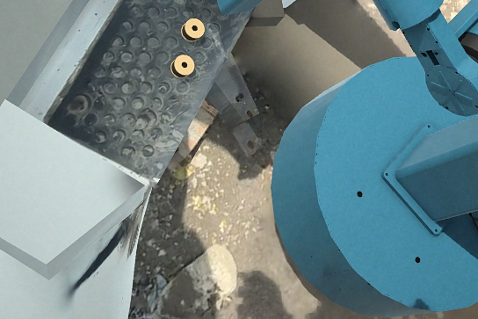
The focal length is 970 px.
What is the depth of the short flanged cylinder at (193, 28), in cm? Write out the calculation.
True span ≈ 3.0 cm
Edge pixels: (184, 38), (201, 22)
Span in pixels = √((201 − 184)² + (38 − 22)²) = 23 px
Distance = focal length × true span / span in pixels = 970 × 3.0 / 23 = 126.5 cm
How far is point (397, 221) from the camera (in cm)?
205.9
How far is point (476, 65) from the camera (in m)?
1.07
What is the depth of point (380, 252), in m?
2.02
